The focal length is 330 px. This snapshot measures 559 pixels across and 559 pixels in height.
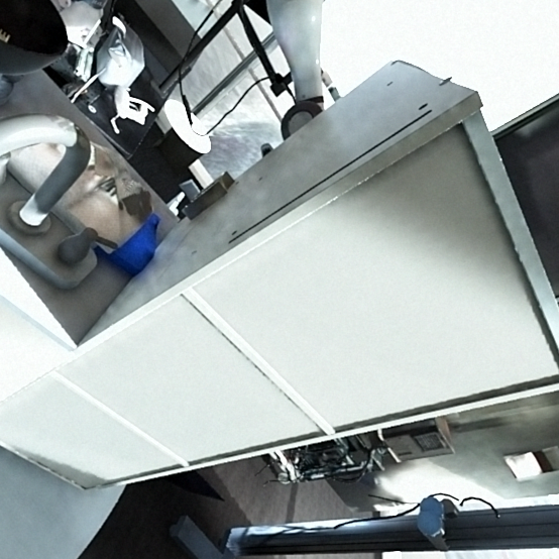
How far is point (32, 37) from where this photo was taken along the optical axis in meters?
0.39

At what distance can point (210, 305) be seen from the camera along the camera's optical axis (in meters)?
0.28

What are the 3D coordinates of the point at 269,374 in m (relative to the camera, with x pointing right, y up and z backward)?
(-0.011, -0.094, -0.322)

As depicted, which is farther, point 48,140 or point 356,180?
point 48,140

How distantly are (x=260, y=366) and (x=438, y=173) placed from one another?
218 millimetres

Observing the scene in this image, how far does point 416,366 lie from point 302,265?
14.2 centimetres

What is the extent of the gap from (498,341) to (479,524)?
1268 mm

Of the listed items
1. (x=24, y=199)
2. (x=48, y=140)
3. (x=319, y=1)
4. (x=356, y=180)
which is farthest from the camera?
(x=319, y=1)

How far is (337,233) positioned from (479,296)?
0.11 metres

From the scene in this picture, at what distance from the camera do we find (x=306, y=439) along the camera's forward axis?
38.5cm

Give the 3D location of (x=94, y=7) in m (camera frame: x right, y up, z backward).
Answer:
(-0.483, 0.706, -0.832)

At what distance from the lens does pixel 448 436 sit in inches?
72.12

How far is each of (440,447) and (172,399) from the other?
73.48 inches

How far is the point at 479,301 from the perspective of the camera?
248 millimetres

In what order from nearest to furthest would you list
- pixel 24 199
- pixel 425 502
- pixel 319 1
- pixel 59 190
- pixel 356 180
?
pixel 356 180
pixel 59 190
pixel 24 199
pixel 319 1
pixel 425 502

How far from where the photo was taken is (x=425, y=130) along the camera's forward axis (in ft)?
0.59

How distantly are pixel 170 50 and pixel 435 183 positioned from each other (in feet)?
5.03

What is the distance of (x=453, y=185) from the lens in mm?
202

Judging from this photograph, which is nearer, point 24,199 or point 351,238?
point 351,238

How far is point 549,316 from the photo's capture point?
9.67 inches

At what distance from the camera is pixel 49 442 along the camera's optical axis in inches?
19.48

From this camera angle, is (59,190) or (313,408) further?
(313,408)

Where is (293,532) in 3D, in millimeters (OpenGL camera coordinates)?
(55, -1132, -1469)
